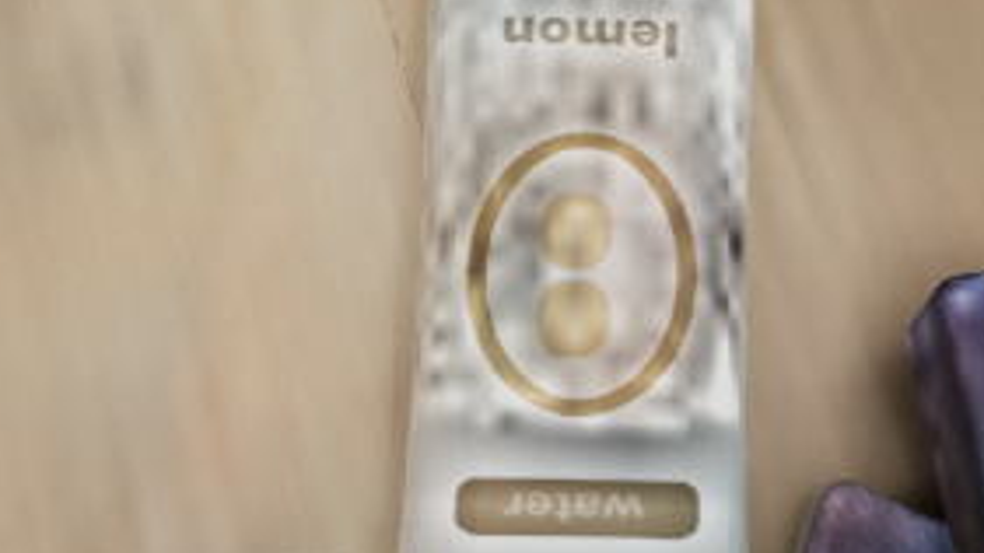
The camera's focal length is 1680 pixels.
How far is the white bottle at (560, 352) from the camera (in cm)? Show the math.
True size ≈ 5.6 cm
Edge pixels: (413, 352), (745, 354)
Size in the image = √((745 − 413)² + (354 − 352)²) = 332 px
Distance from the camera = focal length × true size ÷ size in the image = 1680 × 5.6 ÷ 332 = 28.3 cm
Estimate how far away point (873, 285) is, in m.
0.340
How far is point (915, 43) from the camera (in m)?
0.357
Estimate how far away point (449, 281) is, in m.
0.282
